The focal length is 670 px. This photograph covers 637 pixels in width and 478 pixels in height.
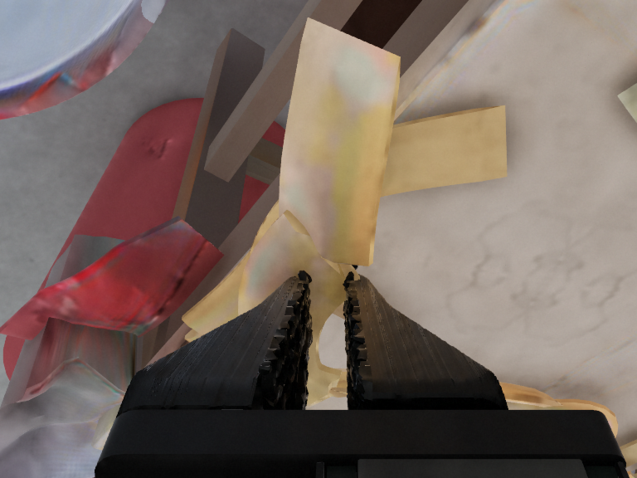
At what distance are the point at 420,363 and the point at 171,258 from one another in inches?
10.33

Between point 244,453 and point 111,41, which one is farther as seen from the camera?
point 111,41

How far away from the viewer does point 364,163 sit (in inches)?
5.54

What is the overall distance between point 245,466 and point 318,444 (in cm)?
1.0

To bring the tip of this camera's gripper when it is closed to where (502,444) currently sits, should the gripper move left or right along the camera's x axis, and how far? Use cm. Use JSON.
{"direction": "right", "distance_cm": 2.1}

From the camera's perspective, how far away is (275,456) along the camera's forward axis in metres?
0.09

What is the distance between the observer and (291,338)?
0.418 feet

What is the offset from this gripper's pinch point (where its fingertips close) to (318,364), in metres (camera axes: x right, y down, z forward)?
(-0.003, 0.020, 0.006)

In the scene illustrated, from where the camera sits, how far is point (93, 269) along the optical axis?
35.7 centimetres

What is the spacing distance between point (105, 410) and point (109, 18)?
8.11 inches

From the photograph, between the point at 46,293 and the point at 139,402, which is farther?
the point at 46,293

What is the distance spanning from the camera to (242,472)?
9.0 cm

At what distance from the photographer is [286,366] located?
12.3cm

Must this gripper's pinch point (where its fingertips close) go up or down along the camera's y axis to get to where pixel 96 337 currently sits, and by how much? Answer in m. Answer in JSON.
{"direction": "down", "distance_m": 0.040}

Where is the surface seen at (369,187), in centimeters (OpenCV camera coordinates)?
(1.1, -1.1, 14.4)

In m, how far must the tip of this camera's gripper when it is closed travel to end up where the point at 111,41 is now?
0.20

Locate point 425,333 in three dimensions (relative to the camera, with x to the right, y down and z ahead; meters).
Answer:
(0.019, 0.017, 0.120)

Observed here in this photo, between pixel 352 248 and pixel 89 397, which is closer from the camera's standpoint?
pixel 352 248

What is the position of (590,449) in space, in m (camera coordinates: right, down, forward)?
(0.036, 0.028, 0.087)

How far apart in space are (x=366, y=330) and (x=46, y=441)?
383mm

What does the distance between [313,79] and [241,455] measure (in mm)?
79

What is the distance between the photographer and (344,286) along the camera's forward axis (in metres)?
0.16

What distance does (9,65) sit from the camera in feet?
1.18

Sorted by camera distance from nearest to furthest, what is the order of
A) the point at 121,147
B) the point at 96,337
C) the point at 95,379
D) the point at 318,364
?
the point at 318,364 < the point at 95,379 < the point at 96,337 < the point at 121,147

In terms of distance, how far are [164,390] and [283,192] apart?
2.82 inches

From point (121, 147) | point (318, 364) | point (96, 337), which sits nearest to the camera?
point (318, 364)

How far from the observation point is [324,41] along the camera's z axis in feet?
0.44
